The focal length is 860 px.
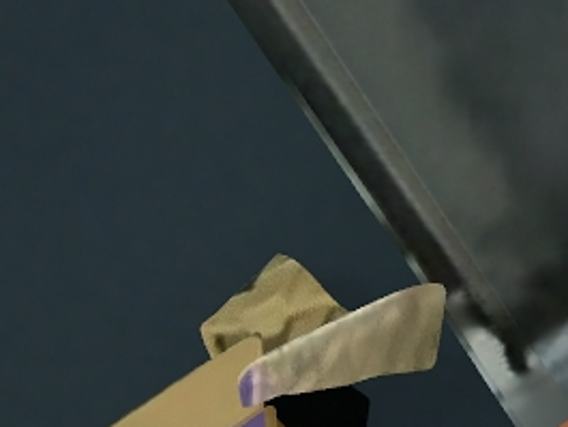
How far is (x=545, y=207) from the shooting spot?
0.308 meters

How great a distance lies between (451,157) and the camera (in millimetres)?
297

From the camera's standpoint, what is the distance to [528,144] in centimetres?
29.9

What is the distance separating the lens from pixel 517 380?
1.083 ft

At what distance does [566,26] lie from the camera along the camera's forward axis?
285 millimetres

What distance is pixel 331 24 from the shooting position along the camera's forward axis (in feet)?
0.904

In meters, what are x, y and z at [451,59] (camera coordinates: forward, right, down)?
(0.284, 0.056, -0.052)

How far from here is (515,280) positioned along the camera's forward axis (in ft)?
1.042

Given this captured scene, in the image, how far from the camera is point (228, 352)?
0.377 meters

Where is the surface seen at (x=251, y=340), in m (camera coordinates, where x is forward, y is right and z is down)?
(0.373, -0.013, 0.055)

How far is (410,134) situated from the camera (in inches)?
11.49
